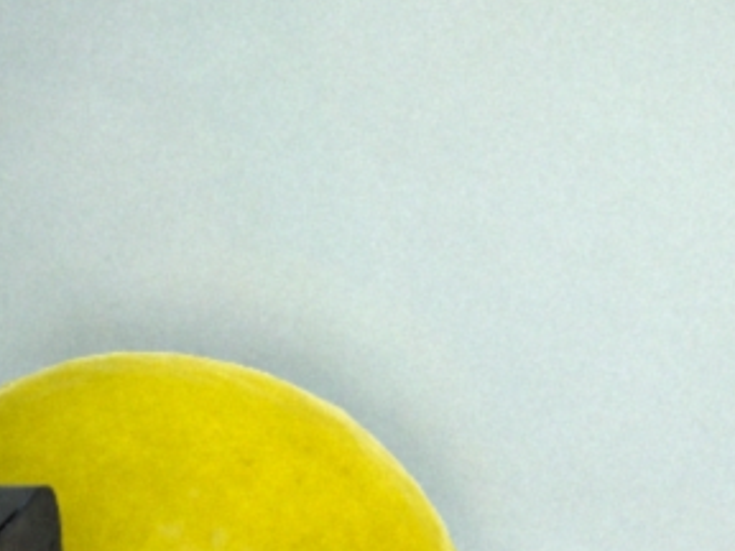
How far back from the lens is the spot at column 133, row 72? Report lengths in inches. No need to be exact. Format: JSON
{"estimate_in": 8}

Give me the direct distance from the spot at column 179, row 177 to the spot at column 659, row 151. Report lengths in inches. No need to be exact. Format: JSON
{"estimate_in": 2}

What's the camera's distance to the spot at column 659, row 151? Report lengths in inches. No need to be exact. Format: JSON
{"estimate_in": 8}

How far is the spot at column 179, row 177 from where the picture was taken? Report lengths in inches. No need to be exact. Format: JSON
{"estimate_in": 8}

how far away is the spot at column 172, row 366 from the camera in this shot
Report lengths in inches. No need to be exact. Format: JSON
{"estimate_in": 7}

What distance separates the spot at column 703, row 80 from the camera? Report lengths in inches. No need to be exact. Format: JSON
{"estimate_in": 8}

